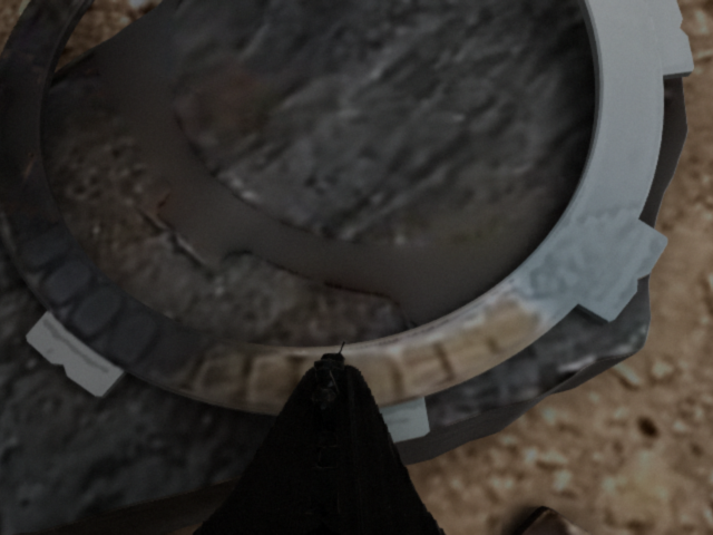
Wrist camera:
**Question:** Depth of the point at (186, 318) from the viewer?
**Answer:** approximately 0.114 m

**Question:** Depth of the point at (577, 134) from the viewer?
**Answer:** approximately 0.123 m

**Question:** Depth of the point at (179, 12) from the viewer?
**Answer:** approximately 0.137 m

**Question:** Depth of the broken clutch plate near (624, 55) from the viewer?
**Answer:** approximately 0.118 m

**Question:** Depth of the point at (702, 86) from the viewer?
**Answer:** approximately 0.158 m

**Question:** Depth of the point at (648, 390) from the viewer?
**Answer:** approximately 0.141 m

**Question:** I'd like the distance from the camera to the point at (656, 397).
**Answer:** approximately 0.140 m

